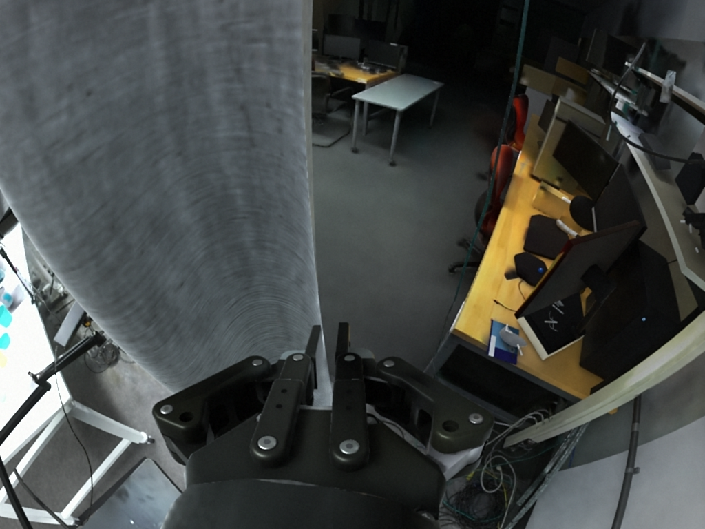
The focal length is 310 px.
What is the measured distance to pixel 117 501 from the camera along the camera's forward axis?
0.46 m

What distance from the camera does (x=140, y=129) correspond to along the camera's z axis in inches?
4.05

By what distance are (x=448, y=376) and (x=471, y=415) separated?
1710 mm

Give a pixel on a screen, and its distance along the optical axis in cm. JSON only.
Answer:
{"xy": [578, 259], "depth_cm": 78.3}

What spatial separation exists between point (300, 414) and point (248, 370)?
0.04 metres

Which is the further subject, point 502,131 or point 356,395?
point 502,131

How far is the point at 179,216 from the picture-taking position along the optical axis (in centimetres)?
14.6

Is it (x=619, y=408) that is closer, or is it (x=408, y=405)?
(x=408, y=405)

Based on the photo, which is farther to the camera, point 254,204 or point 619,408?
point 619,408

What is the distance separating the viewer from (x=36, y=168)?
0.06m

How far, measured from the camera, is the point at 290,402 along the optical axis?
10.1cm

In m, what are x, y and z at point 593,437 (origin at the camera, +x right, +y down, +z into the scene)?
(1.315, 0.940, 1.150)

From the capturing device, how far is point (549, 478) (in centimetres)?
115.3

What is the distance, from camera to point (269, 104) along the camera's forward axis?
0.12 metres

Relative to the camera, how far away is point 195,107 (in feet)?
0.39

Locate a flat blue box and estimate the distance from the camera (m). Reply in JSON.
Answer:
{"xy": [503, 337], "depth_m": 1.142}

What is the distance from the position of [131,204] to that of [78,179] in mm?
31

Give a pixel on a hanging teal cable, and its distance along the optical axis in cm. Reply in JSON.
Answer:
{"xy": [524, 29], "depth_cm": 31.8}

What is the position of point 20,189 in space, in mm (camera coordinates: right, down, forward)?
(-116, -26, 62)

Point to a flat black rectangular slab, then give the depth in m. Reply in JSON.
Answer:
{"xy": [529, 327], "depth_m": 1.160}

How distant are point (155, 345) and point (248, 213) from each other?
97 mm
